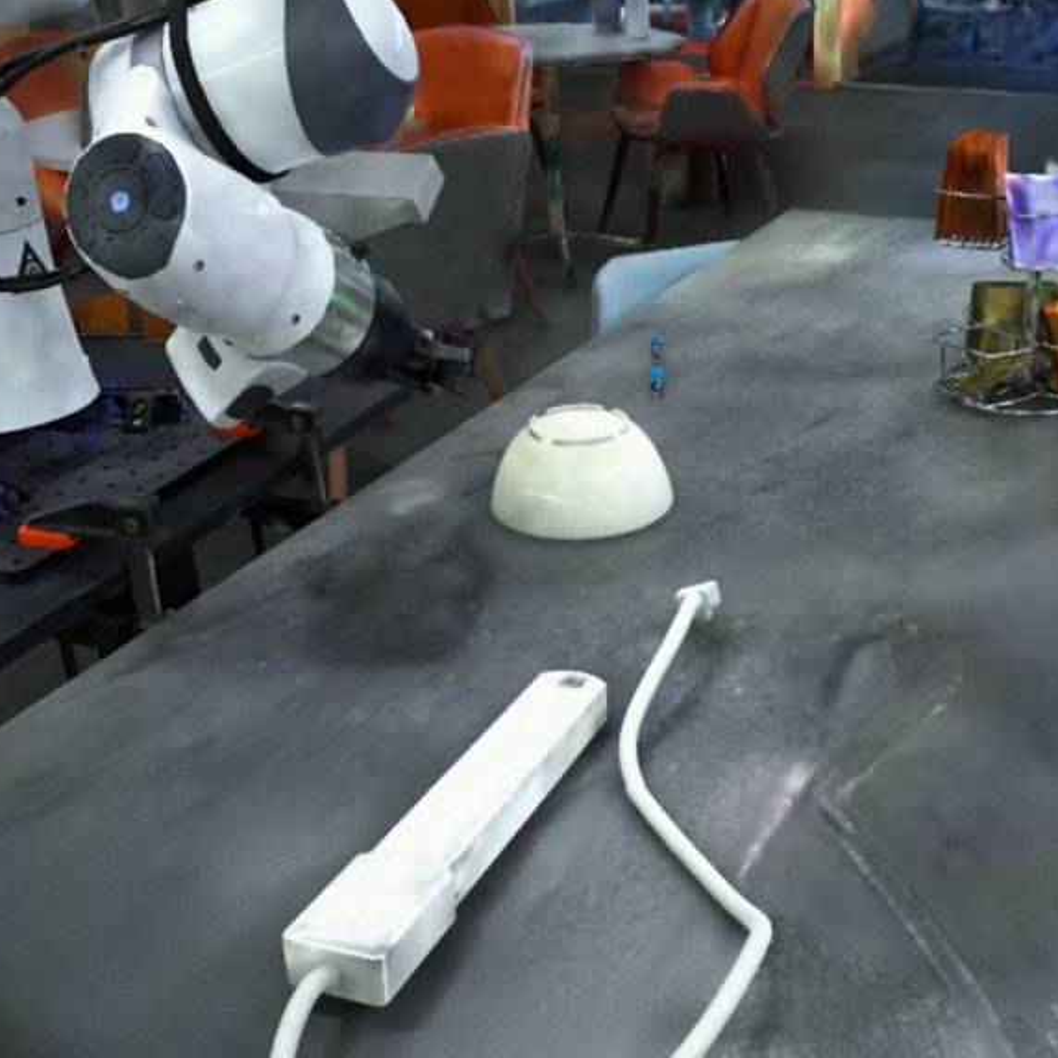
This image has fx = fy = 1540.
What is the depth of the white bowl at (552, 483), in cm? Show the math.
Real size ~ 12.0 cm
Edges: (498, 472), (667, 472)
Apparent size = 667 - 498 = 169 px
Depth = focal length * real size / apparent size = 1540 * 12.0 / 169 = 109.3 cm
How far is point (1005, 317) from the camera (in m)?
1.320
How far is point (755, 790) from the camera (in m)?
0.791
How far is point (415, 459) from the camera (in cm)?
120.2
